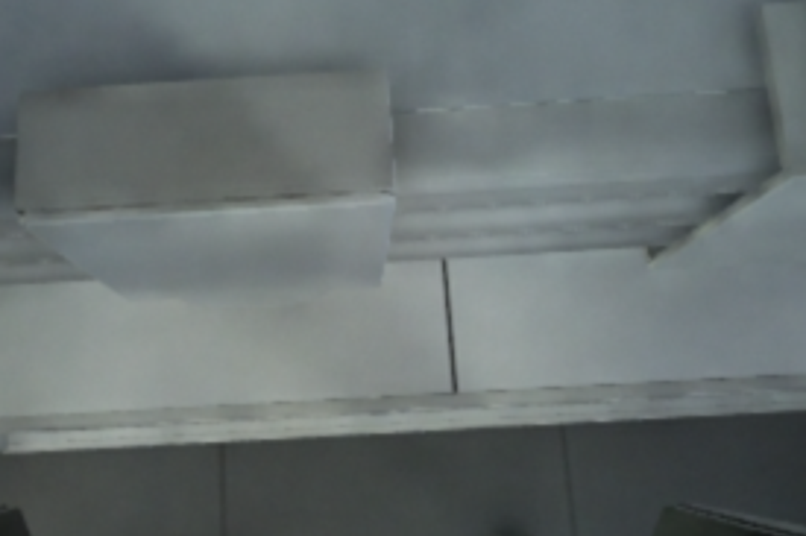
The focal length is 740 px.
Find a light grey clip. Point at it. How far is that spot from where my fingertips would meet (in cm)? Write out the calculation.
Where the fingertips would meet: at (340, 495), depth: about 9.8 cm
Light grey clip: at (136, 162), depth: about 11.7 cm
Forward = object depth - fingertip depth = 11.7 - 9.8 = 1.9 cm
Right of the fingertips: about -3.2 cm
Down from the fingertips: about -4.8 cm
Straight-line distance = sqrt(forward^2 + right^2 + down^2) = sqrt(1.9^2 + (-3.2)^2 + (-4.8)^2) = 6.1 cm
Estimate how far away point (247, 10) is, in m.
0.128
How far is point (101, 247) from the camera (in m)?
0.130
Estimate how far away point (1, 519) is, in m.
0.093
